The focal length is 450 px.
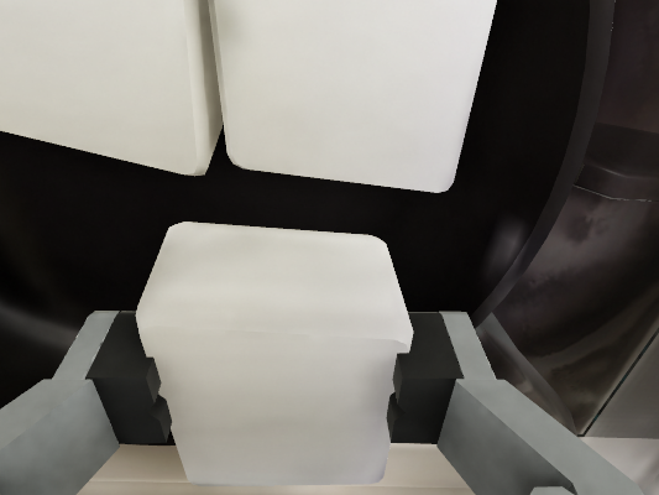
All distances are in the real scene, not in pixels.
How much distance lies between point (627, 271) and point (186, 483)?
0.240 meters

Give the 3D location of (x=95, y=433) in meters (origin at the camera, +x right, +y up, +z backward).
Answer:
(-0.038, -0.030, -0.071)

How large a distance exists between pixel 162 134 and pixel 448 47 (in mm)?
54

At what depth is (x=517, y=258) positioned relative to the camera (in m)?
0.110

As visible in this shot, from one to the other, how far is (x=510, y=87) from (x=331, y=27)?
0.047 m

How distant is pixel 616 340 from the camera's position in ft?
0.654

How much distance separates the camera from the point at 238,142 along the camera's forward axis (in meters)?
0.085

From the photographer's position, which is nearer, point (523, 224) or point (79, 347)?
point (79, 347)

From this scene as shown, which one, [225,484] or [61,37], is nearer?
[61,37]

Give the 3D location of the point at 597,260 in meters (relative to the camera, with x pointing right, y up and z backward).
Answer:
(0.106, -0.005, -0.183)

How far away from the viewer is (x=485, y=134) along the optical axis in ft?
0.364

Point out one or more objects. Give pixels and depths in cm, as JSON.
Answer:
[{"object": "white tofu block", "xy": [240, 303], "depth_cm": 7.2}]

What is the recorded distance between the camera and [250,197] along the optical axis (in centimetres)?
12.5

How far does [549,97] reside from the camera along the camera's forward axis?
0.309ft

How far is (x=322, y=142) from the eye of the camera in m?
0.086

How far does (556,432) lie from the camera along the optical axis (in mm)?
62

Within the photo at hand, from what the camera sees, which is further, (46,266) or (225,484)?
(46,266)

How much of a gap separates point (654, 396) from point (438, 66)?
0.220 meters
